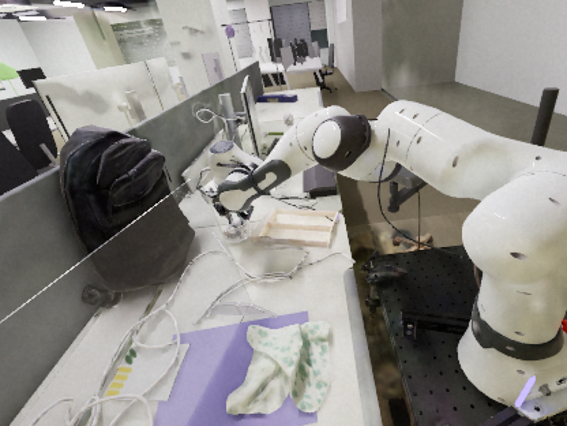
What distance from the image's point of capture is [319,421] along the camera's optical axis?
57.9 centimetres

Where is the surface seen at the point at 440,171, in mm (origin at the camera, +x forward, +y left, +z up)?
(397, -233, 61)

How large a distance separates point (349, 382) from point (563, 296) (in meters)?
0.43

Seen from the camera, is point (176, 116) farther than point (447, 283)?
Yes

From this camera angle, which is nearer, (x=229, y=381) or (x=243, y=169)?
(x=229, y=381)

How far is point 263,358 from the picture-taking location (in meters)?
0.69

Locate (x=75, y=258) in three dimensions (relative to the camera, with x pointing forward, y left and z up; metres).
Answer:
(0.911, 0.558, -0.120)

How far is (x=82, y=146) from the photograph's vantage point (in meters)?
0.84

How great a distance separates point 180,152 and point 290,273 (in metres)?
0.97

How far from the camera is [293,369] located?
608mm

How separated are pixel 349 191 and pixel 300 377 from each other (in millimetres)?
2264

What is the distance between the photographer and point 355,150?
48.8 centimetres

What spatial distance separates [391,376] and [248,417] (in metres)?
0.94

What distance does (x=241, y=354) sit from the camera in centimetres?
73.4

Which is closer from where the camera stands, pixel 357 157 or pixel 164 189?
pixel 357 157

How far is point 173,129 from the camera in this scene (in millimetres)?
1491

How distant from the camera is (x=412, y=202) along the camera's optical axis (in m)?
2.40
